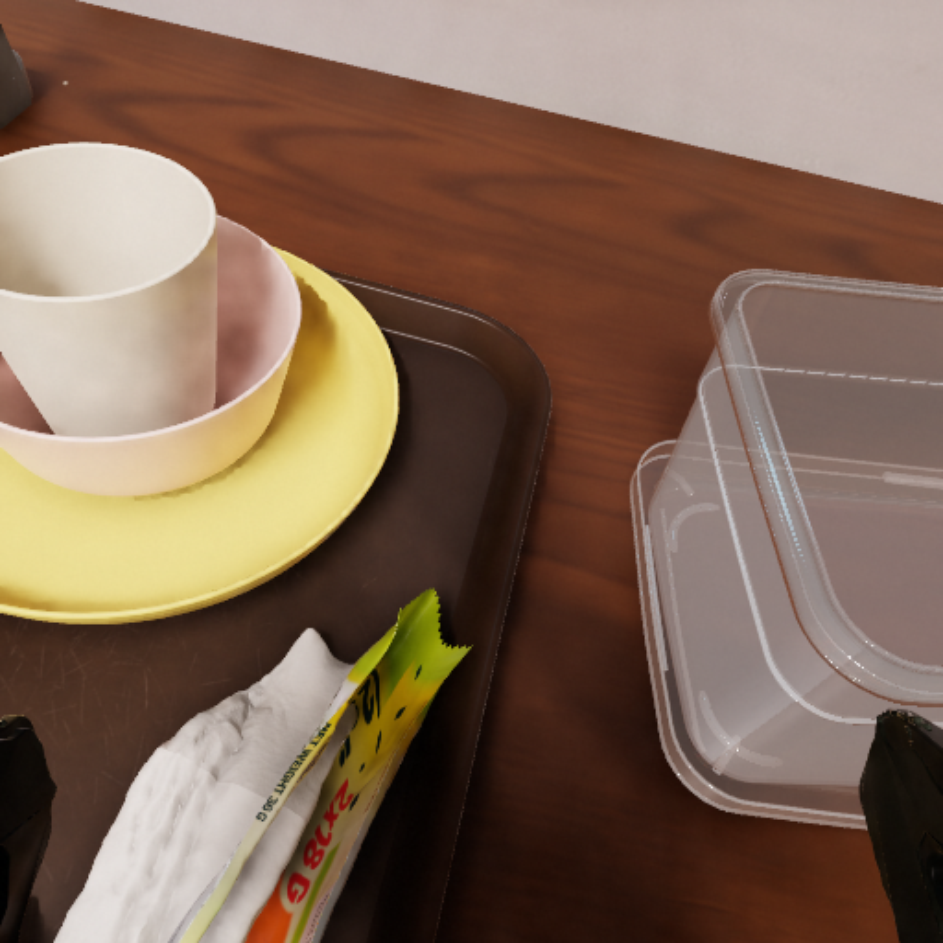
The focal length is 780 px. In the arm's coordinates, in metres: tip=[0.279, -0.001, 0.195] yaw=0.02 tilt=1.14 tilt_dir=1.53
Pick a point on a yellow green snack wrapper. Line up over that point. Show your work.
Yellow green snack wrapper: at (304, 896)
Going straight down, the gripper lands at: (385, 938)
Error right in the picture ≈ -0.022 m
Error up in the picture ≈ 0.008 m
Picture right, in the arm's axes = (cos(yaw), sin(yaw)) = (cos(0.02), sin(0.02)) = (1.000, 0.020)
Picture up, in the arm's axes = (-sin(yaw), cos(yaw)) = (-0.020, 1.000)
Move = error right × picture right + error up × picture up = -0.022 × (1.000, 0.020) + 0.008 × (-0.020, 1.000) = (-0.022, 0.008) m
Target = tip + move = (0.279, -0.001) + (-0.022, 0.008) = (0.257, 0.007) m
Length of the move = √((-0.022)² + 0.008²) = 0.023 m
Already lined up (within 0.02 m)? 0.023 ≥ 0.02, so no
